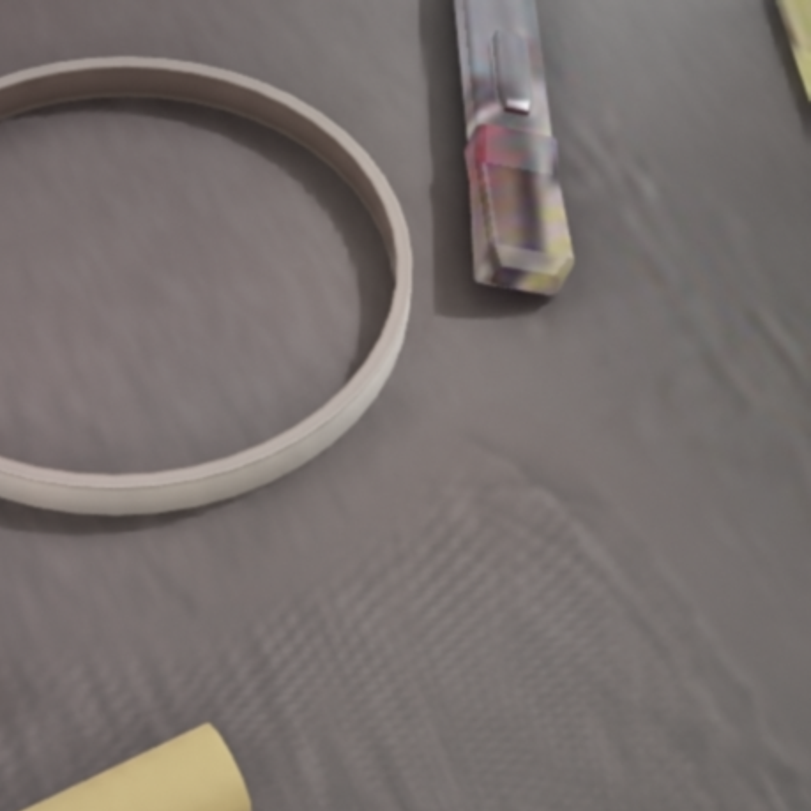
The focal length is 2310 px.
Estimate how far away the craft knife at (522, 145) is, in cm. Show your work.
Physical span: about 1.4 cm
Endpoints: (465, 150), (556, 143)
Span in pixels = sqrt((556 - 465)^2 + (150 - 143)^2) = 91 px
Distance = focal length * physical span / span in pixels = 2310 * 1.4 / 91 = 35.5 cm
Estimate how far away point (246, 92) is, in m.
0.35
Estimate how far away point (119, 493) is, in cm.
30.5
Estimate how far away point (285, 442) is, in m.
0.31
